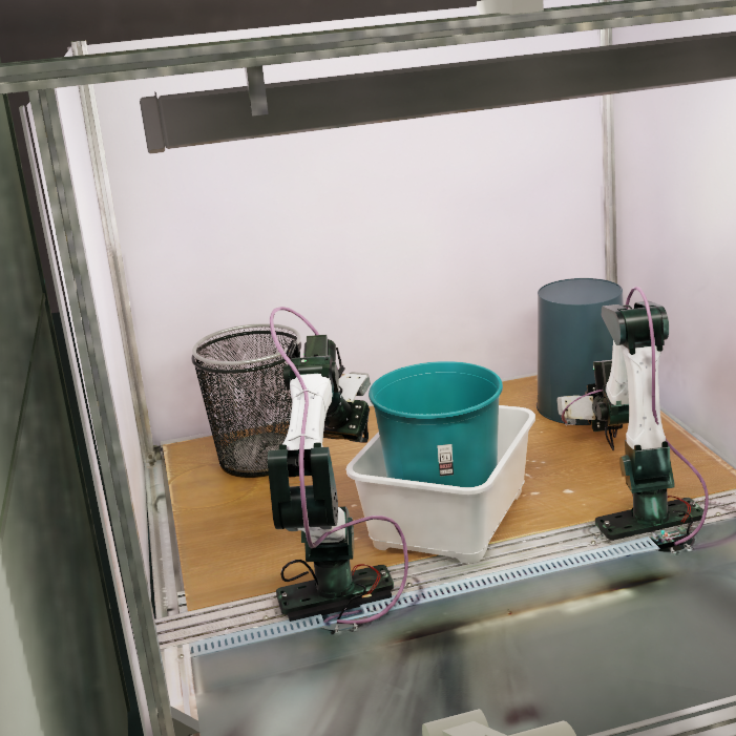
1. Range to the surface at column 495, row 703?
5.2 feet
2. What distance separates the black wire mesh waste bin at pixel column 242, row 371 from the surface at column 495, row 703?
3.0 feet
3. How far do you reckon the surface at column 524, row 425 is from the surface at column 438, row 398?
0.6 feet
